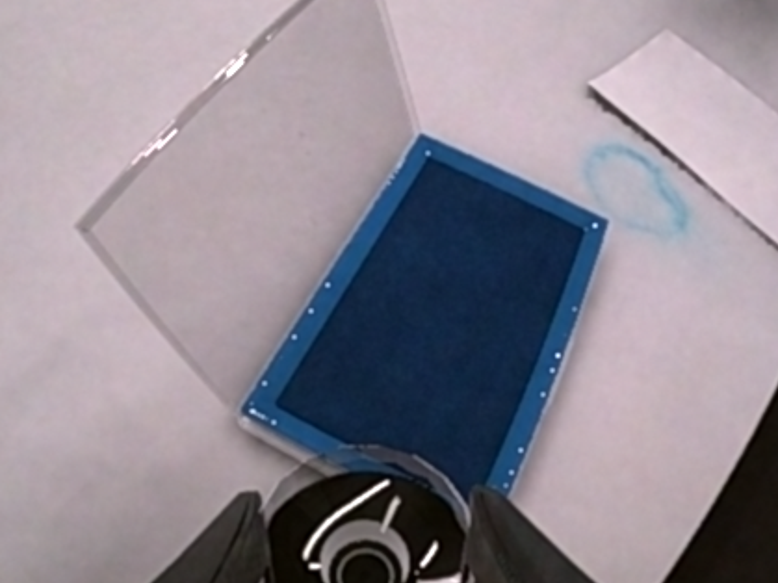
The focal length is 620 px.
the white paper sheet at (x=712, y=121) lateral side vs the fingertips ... right
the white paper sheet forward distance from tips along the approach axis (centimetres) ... 23.0
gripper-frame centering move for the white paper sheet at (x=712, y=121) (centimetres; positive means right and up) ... [19.3, 3.2]
